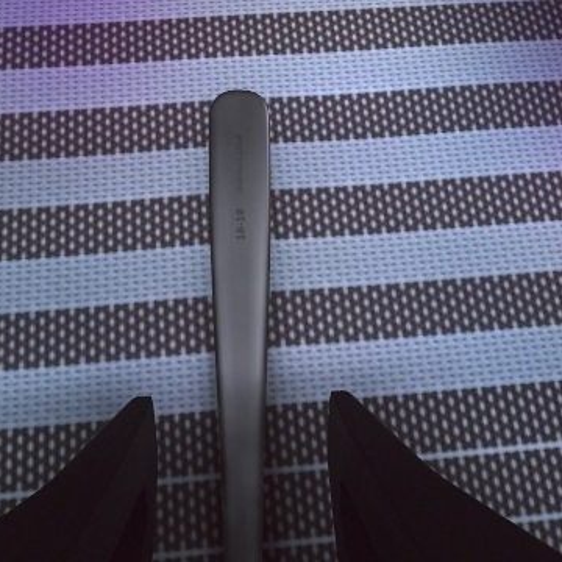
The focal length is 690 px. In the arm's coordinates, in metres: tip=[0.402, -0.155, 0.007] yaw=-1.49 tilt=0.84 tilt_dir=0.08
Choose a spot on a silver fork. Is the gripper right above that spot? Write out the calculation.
Silver fork: at (242, 186)
Going straight down, the gripper lands at: (242, 428)
Offset right in the picture: about 0.001 m
Offset up in the picture: about 0.050 m
Picture right, in the arm's axes = (cos(yaw), sin(yaw)) = (cos(-1.49), sin(-1.49)) = (0.081, -0.997)
Picture up, in the arm's axes = (-sin(yaw), cos(yaw)) = (0.997, 0.081)
Move = offset right * picture right + offset up * picture up = 0.001 * (0.081, -0.997) + 0.050 * (0.997, 0.081) = (0.050, 0.003) m
Target = tip + move = (0.402, -0.155) + (0.050, 0.003) = (0.452, -0.152) m
Length of the move = sqrt(0.050^2 + 0.003^2) = 0.050 m
Lined up (within 0.02 m)? 0.050 >= 0.02, so no
